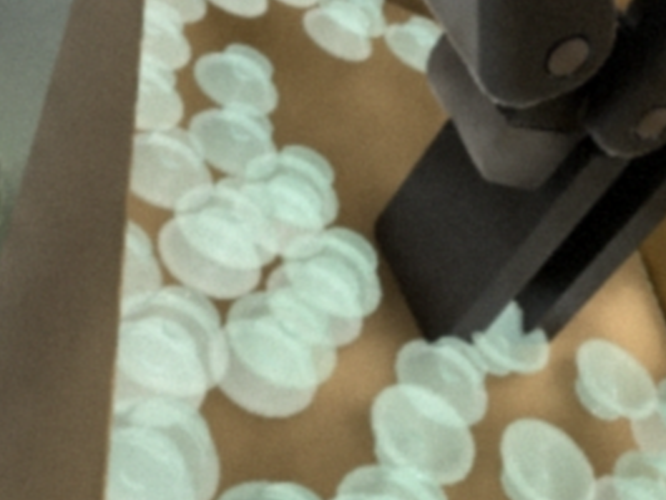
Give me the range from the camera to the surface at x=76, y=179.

By my estimate, the surface at x=76, y=179 is 90 millimetres from the camera.

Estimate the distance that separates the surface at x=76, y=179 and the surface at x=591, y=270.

A straight line from the surface at x=76, y=179 to the surface at x=591, y=270 would be 77 millimetres long.

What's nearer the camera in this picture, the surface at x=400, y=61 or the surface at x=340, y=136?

Of the surface at x=400, y=61 and the surface at x=340, y=136, the shallower in depth is the surface at x=340, y=136.

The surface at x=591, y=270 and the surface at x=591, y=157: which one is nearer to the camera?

Of the surface at x=591, y=270 and the surface at x=591, y=157, nearest the camera position is the surface at x=591, y=157.

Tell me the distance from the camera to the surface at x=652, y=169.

The surface at x=652, y=169 sits 134 millimetres from the camera.

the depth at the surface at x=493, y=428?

Seen from the camera, the surface at x=493, y=428 lies at a depth of 141 millimetres.

